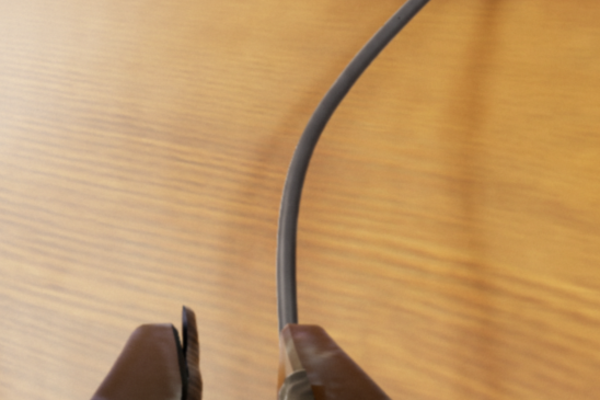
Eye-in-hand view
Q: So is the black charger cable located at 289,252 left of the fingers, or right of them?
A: The black charger cable located at 289,252? right.
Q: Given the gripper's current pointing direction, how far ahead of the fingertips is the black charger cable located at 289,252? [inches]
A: Around 3.2 in forward.
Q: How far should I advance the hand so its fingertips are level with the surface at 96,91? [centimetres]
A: I'd say 17.7 cm.
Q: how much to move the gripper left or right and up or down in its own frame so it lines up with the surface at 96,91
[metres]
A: Go 0.031 m left and 0.051 m down.
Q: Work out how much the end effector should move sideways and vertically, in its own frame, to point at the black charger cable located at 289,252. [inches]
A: Move 0.6 in right and 1.6 in down.
